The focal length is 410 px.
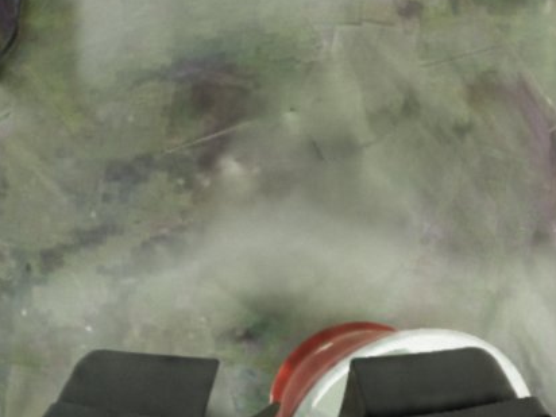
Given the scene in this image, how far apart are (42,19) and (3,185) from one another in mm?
148

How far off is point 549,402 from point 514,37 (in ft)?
0.974

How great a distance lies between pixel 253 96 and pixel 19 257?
0.193 meters

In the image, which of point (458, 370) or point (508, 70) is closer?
point (458, 370)

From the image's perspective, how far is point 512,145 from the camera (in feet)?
0.860

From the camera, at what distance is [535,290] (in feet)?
0.774

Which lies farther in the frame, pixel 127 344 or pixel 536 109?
pixel 536 109

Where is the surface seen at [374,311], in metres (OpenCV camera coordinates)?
(0.057, 0.062, 0.233)

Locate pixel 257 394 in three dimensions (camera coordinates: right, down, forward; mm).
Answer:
(-13, 108, 219)

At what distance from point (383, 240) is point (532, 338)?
12.8 centimetres

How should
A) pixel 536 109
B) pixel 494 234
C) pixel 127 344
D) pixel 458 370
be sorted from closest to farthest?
pixel 458 370
pixel 127 344
pixel 494 234
pixel 536 109

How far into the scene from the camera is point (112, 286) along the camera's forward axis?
9.14 inches

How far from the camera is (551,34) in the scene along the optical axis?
293mm

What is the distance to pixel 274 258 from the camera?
0.785 ft

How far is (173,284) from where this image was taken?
0.234 m

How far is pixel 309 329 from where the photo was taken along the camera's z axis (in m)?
0.229

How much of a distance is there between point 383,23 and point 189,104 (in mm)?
161

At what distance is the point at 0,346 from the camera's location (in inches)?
8.61

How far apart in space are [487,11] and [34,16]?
0.400 m

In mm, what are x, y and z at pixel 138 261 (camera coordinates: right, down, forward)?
(-85, 33, 237)

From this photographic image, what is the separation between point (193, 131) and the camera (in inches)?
10.15

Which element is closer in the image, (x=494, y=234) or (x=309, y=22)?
(x=494, y=234)

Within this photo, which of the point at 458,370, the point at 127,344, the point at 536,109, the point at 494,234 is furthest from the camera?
the point at 536,109
